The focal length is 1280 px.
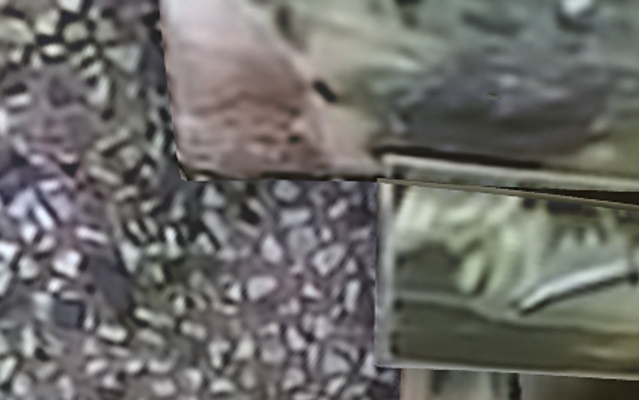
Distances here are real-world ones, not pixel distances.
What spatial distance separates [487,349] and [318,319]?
38mm

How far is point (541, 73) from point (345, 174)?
27 millimetres

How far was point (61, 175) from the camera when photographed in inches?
7.22

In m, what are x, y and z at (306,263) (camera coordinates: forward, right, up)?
(0.187, -0.002, -0.009)

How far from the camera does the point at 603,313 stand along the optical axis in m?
0.154

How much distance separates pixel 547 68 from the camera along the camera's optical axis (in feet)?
0.477

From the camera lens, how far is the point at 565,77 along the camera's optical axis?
14.6cm

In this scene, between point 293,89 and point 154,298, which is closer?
point 293,89

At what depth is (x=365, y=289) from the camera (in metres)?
0.188

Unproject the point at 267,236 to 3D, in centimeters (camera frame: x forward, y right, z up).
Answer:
(18.6, -0.7, -0.5)

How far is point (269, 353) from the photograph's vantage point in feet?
0.631

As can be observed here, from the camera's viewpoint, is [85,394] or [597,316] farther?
[85,394]

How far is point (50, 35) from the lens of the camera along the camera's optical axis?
0.176 metres

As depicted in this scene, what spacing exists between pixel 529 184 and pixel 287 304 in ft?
0.162

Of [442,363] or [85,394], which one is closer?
[442,363]

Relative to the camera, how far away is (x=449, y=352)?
15.9 centimetres

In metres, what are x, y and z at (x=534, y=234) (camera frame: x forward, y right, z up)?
(0.152, 0.026, -0.004)

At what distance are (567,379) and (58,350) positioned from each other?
7.5 cm

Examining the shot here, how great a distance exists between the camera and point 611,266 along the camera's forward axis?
152 millimetres

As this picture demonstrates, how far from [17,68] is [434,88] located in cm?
6.2

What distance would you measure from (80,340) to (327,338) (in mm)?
36
